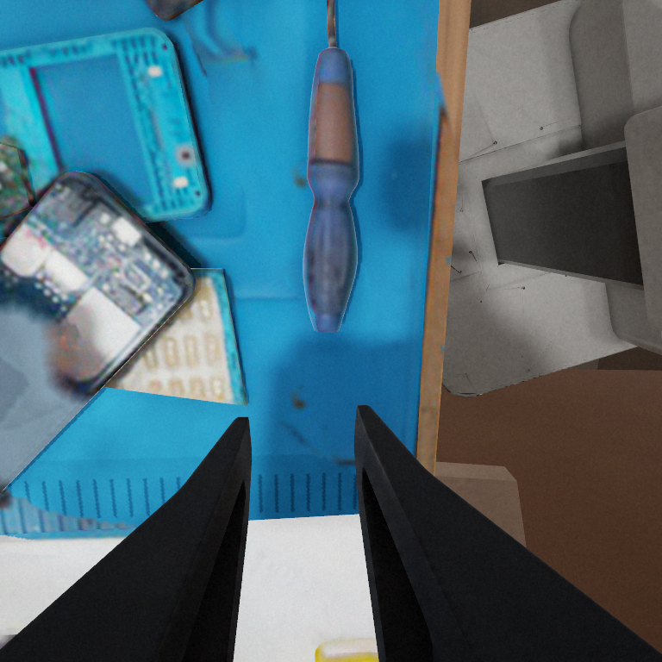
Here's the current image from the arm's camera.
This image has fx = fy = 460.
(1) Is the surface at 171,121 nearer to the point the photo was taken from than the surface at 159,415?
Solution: Yep.
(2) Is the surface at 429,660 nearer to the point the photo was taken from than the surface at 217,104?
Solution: Yep.
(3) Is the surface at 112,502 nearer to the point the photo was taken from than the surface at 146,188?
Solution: Nope.
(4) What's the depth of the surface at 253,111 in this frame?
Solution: 142 millimeters.
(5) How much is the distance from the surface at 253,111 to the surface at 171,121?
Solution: 25 millimeters.
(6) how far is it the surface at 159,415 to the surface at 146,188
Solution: 78 millimeters.
